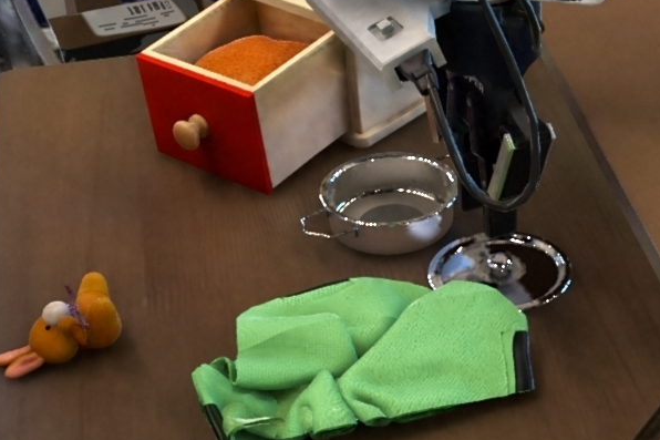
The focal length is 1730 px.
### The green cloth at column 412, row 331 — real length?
210mm

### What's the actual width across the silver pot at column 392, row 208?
93mm

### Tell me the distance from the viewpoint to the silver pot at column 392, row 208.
1261mm

